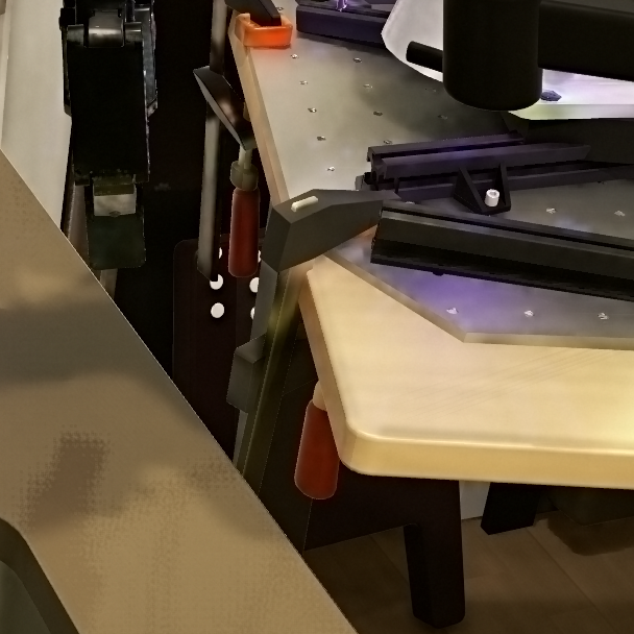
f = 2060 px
range to the spot at pixel (608, 262) (centimeters)	110.6
depth to the spot at pixel (356, 575) (centimeters)	230.6
the spot at pixel (27, 218) z-depth (centimeters)	99.1
camera depth of the spot at pixel (528, 554) (centimeters)	239.2
the spot at pixel (469, 594) distance from lens (centimeters)	230.7
sensor-to-spot at pixel (389, 169) distance (centimeters)	115.5
